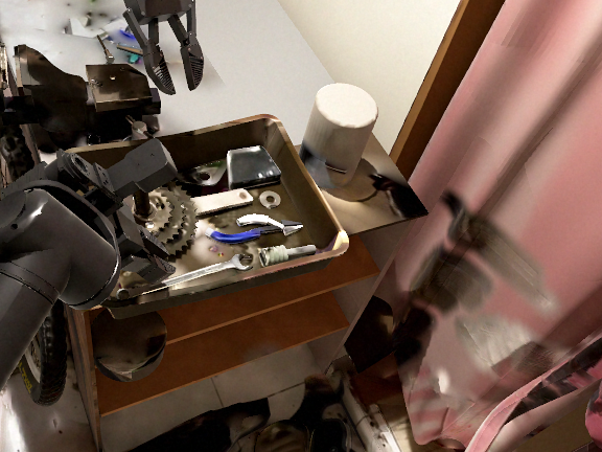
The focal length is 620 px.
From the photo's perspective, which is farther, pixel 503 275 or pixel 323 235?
pixel 503 275

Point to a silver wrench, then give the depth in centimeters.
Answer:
(236, 266), 96.9 centimeters

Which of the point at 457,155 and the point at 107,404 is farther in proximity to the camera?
the point at 107,404

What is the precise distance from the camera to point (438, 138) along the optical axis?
1.176m

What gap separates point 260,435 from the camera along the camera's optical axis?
5.108 feet

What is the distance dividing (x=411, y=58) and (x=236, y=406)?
910 mm

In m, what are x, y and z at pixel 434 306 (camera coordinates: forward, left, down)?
(1.367, -0.293, 0.176)

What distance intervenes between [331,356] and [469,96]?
2.689 ft

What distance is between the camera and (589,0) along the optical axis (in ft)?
2.856

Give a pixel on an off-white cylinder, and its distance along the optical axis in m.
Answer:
(347, 120), 1.006 m

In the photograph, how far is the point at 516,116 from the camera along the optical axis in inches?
40.55

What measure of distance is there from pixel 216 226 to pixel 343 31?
1.872 ft

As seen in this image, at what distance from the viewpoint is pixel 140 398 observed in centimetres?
127.9

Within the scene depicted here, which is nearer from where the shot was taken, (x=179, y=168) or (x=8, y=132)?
(x=179, y=168)

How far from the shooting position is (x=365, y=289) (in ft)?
4.538

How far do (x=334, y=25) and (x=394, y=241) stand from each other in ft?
1.625

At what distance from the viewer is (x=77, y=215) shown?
66.8 centimetres

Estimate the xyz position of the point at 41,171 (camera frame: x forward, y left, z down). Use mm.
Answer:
(662, 282, -60)

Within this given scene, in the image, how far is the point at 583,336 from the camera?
1034mm
